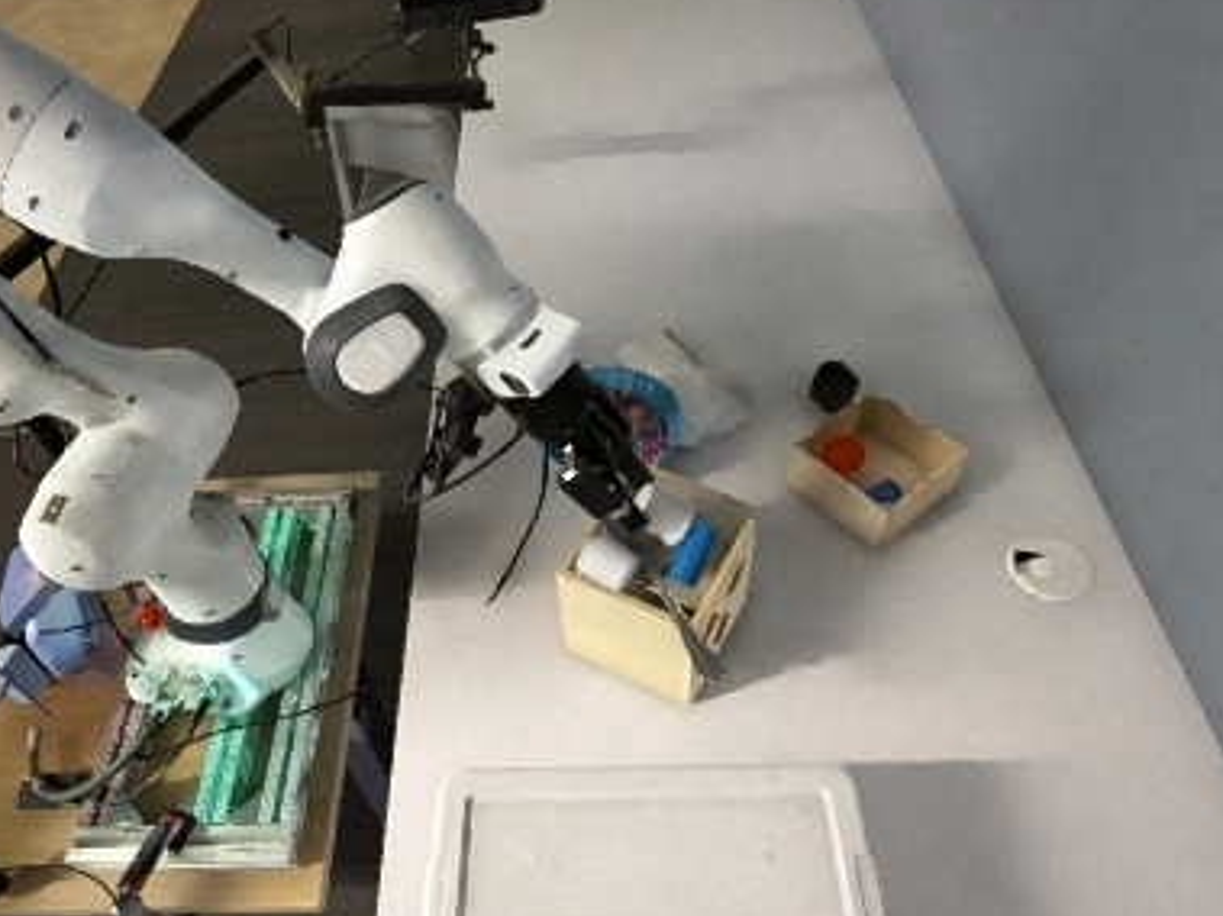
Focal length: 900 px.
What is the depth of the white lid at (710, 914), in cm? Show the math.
Actual span: about 34.0 cm
Edge pixels: (423, 914), (889, 914)
Span in the image = 889 - 423 = 466 px
Depth = focal length * actual span / span in the image = 900 * 34.0 / 466 = 65.7 cm
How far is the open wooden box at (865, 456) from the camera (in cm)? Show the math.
Actual span: about 14.5 cm
Edge pixels: (823, 424), (929, 506)
Span in the image = sqrt((929 - 823)^2 + (506 - 424)^2) = 134 px
Depth = focal length * actual span / span in the image = 900 * 14.5 / 134 = 97.4 cm
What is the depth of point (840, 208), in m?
1.365
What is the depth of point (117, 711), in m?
1.056
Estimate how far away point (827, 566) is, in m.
0.976
